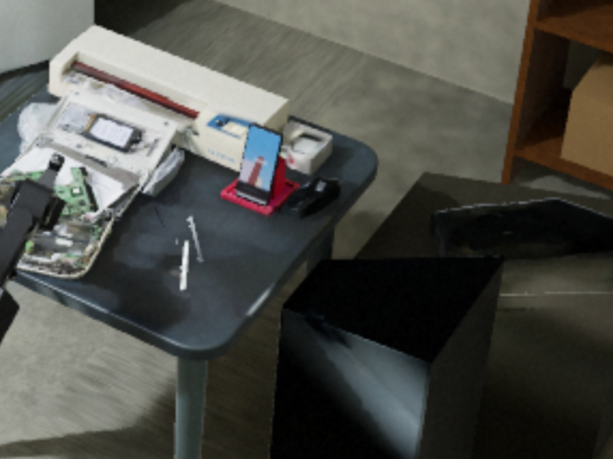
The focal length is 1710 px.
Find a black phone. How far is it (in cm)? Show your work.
Pixel: (258, 166)
Edges: (250, 201), (267, 126)
Size in the image = sqrt((267 - 250)**2 + (201 - 126)**2) = 77 px
Real size ~ 16.5 cm
Distance from the camera = focal length * real size / size in the image = 1710 * 16.5 / 77 = 366.4 cm
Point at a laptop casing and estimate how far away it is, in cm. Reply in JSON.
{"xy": [108, 161], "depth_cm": 360.8}
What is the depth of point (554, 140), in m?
4.77
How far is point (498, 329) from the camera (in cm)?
364.3
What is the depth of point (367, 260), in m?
3.49
